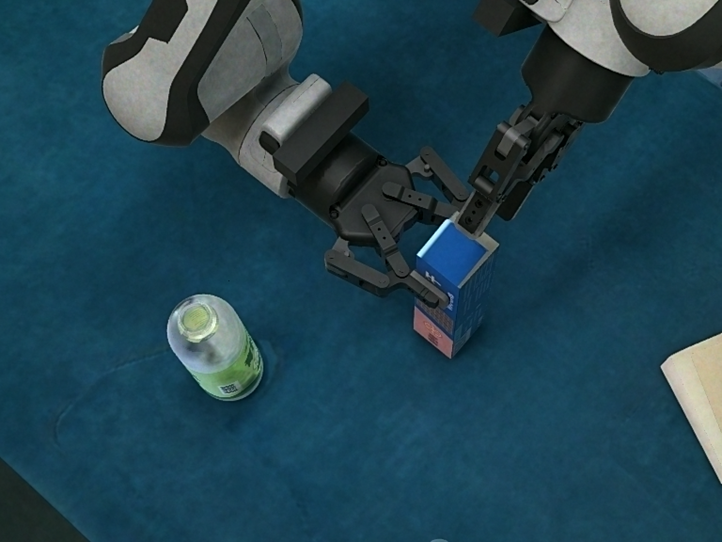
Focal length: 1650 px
the blue cookie box near (463, 317) behind the spot at (624, 90) (depth)	0.22 m
the spot at (335, 167) camera depth	1.36 m
depth at the clear bottle near (211, 343)	1.36 m
the spot at (501, 138) depth (from camera)	1.17 m
the spot at (211, 362) z distance from camera	1.38 m
the spot at (483, 251) observed depth	1.31 m
lens-to-spot at (229, 48) distance	1.30 m
depth reading for the spot at (508, 128)	1.17 m
